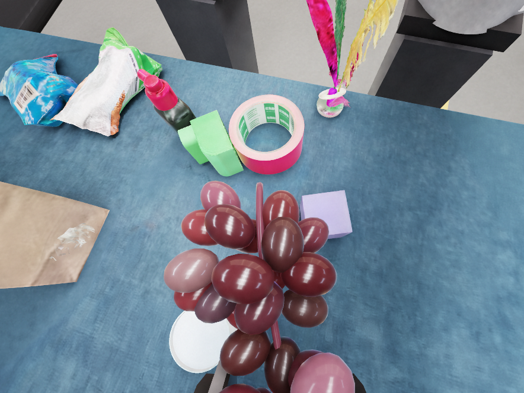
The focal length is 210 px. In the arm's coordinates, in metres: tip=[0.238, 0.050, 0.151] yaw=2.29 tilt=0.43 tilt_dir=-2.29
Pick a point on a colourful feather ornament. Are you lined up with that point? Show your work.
Colourful feather ornament: at (315, 2)
Where the gripper would land: (286, 306)
Gap right in the image ≈ 0.032 m
Gap up in the image ≈ 0.281 m
Image right, in the arm's axes = (cos(yaw), sin(yaw)) = (cos(2.29), sin(2.29)) = (-0.659, 0.752)
Image up, in the arm's axes = (-sin(yaw), cos(yaw)) = (-0.752, -0.659)
Move = gap right * image right + gap up * image up = 0.032 * (-0.659, 0.752) + 0.281 * (-0.752, -0.659) = (-0.232, -0.161) m
Target = tip + move = (0.238, 0.050) + (-0.232, -0.161) = (0.006, -0.111) m
Length of the move = sqrt((-0.232)^2 + (-0.161)^2) = 0.282 m
Lined up (within 0.02 m)? 0.282 >= 0.02, so no
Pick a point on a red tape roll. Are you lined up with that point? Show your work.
Red tape roll: at (294, 124)
Where the gripper would land: (286, 306)
Gap right in the image ≈ 0.014 m
Gap up in the image ≈ 0.232 m
Image right, in the arm's axes = (cos(yaw), sin(yaw)) = (cos(2.29), sin(2.29)) = (-0.659, 0.752)
Image up, in the arm's axes = (-sin(yaw), cos(yaw)) = (-0.752, -0.659)
Move = gap right * image right + gap up * image up = 0.014 * (-0.659, 0.752) + 0.232 * (-0.752, -0.659) = (-0.184, -0.142) m
Target = tip + move = (0.238, 0.050) + (-0.184, -0.142) = (0.054, -0.092) m
Length of the move = sqrt((-0.184)^2 + (-0.142)^2) = 0.232 m
Lined up (within 0.02 m)? 0.232 >= 0.02, so no
